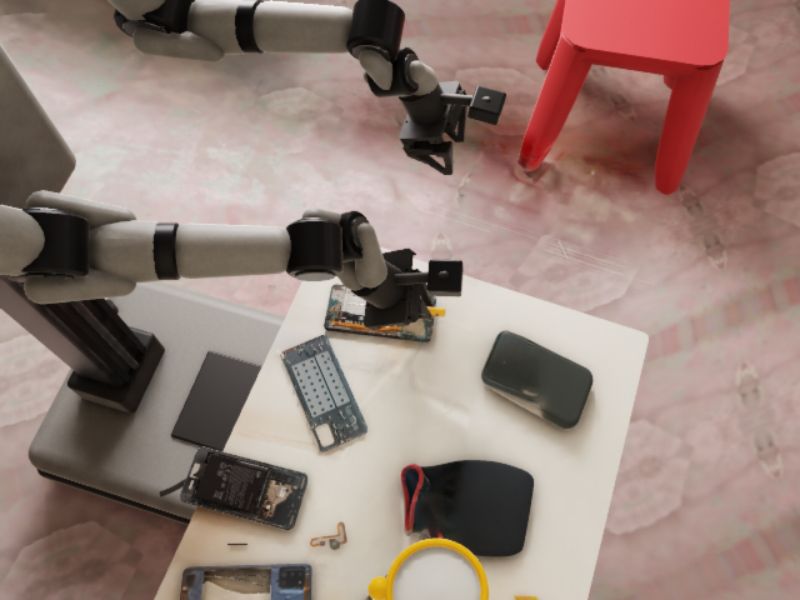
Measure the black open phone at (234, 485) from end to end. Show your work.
True span ≈ 15.5 cm
Opposite edges: (188, 473), (301, 503)
Span in pixels = √((301 - 188)² + (503 - 473)²) = 117 px
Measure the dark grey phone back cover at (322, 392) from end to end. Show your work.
True span ≈ 15.6 cm
Opposite edges: (302, 343), (344, 442)
Span in pixels = √((344 - 302)² + (442 - 343)²) = 108 px
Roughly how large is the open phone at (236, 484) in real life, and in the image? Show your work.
True span ≈ 8.7 cm
Opposite edges: (202, 475), (265, 492)
Span in pixels = √((265 - 202)² + (492 - 475)²) = 65 px
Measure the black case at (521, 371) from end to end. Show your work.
True span ≈ 14.5 cm
Opposite edges: (487, 355), (584, 403)
Span in pixels = √((584 - 487)² + (403 - 355)²) = 108 px
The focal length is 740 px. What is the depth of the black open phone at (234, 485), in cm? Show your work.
Depth = focal length × true span / span in pixels = 740 × 15.5 / 117 = 98.0 cm
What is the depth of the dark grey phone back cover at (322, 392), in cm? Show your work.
Depth = focal length × true span / span in pixels = 740 × 15.6 / 108 = 106.9 cm
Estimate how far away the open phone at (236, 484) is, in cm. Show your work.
Depth = focal length × true span / span in pixels = 740 × 8.7 / 65 = 99.0 cm
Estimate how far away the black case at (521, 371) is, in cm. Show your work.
Depth = focal length × true span / span in pixels = 740 × 14.5 / 108 = 99.4 cm
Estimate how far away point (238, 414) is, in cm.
154.4
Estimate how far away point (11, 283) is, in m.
1.079
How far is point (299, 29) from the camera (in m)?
0.891
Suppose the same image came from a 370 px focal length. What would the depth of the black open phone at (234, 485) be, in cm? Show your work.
Depth = focal length × true span / span in pixels = 370 × 15.5 / 117 = 49.0 cm
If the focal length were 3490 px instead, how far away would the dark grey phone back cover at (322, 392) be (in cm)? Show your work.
Depth = focal length × true span / span in pixels = 3490 × 15.6 / 108 = 504.1 cm
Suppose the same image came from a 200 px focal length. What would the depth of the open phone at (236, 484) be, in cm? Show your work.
Depth = focal length × true span / span in pixels = 200 × 8.7 / 65 = 26.8 cm
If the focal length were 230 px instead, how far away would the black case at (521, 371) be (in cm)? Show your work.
Depth = focal length × true span / span in pixels = 230 × 14.5 / 108 = 30.9 cm
